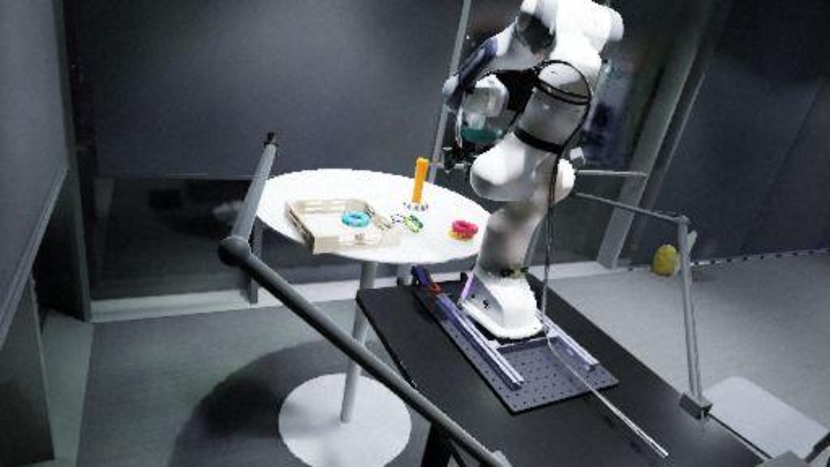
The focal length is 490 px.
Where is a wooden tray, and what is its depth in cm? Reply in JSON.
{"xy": [320, 224], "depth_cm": 158.1}
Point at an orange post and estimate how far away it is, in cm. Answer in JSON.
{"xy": [410, 203], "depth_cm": 184.5}
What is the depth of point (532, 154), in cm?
100.2
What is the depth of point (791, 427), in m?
2.045
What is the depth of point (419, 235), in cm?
163.3
